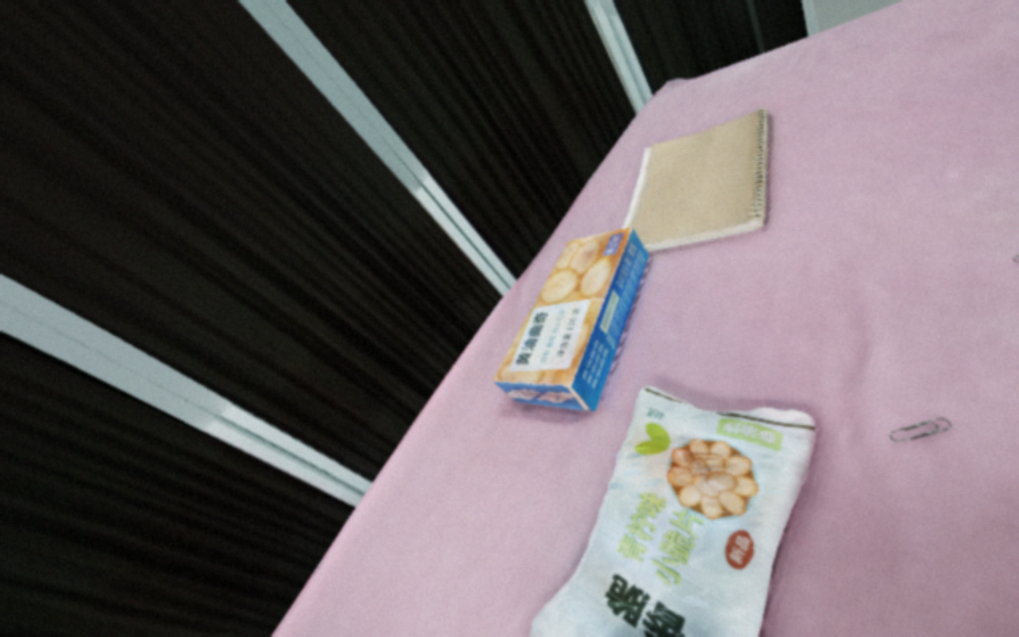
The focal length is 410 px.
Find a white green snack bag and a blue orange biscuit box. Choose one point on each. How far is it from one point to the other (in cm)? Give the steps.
White green snack bag: at (712, 491), depth ≈ 24.5 cm
Blue orange biscuit box: at (538, 357), depth ≈ 40.0 cm
Gap across the image ≈ 11.3 cm
Depth gap = 40.0 - 24.5 = 15.5 cm
Distance = √(gap across the image² + depth gap²) = √(11.3² + 15.5²) = 19.2 cm
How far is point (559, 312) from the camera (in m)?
0.42
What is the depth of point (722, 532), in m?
0.23
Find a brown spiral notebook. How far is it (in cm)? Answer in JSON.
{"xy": [680, 199], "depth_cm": 48.7}
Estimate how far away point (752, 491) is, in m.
0.24
